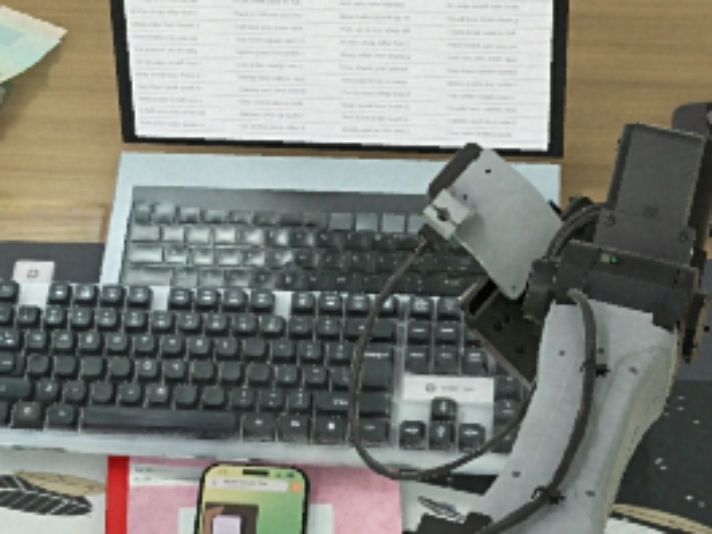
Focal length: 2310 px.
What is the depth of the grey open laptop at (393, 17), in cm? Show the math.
Actual size ~ 32.0 cm
Edge pixels: (110, 14), (568, 20)
Size in the image = sqrt((568 - 110)**2 + (20 - 14)**2) = 458 px
Depth = focal length * actual size / size in the image = 2310 * 32.0 / 458 = 161.4 cm
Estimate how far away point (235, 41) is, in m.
1.64
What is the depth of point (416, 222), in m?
1.63
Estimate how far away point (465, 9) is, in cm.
159.3
